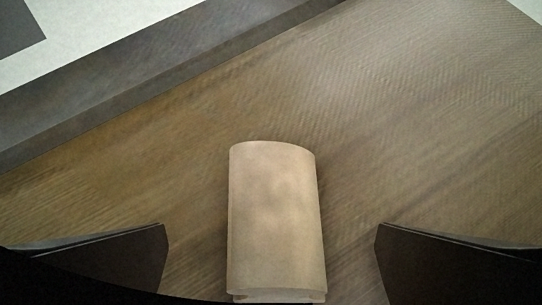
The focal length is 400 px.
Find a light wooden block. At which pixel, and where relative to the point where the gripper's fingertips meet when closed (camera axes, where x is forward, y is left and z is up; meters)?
(272, 180), offset (0.003, 0.000, 0.017)

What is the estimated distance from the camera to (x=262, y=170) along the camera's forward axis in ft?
0.443

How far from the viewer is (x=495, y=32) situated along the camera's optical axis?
203 mm

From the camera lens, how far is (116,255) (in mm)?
90

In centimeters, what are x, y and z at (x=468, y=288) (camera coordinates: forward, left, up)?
(7.3, -3.6, -2.5)

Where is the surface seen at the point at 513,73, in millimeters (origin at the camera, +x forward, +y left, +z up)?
(191, -115, 38)

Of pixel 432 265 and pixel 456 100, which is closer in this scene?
pixel 432 265

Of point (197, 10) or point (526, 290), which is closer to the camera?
point (526, 290)

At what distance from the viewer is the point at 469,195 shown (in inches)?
6.38

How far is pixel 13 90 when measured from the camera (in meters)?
0.193

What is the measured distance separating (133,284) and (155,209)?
0.063 metres

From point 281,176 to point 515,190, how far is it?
0.326 feet

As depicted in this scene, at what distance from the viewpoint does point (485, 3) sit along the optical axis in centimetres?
21.3

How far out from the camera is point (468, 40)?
0.201 metres

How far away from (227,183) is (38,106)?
0.324 feet

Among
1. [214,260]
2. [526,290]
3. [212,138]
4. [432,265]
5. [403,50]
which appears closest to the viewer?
[526,290]

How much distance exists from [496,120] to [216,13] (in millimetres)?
147

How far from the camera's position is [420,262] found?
94mm
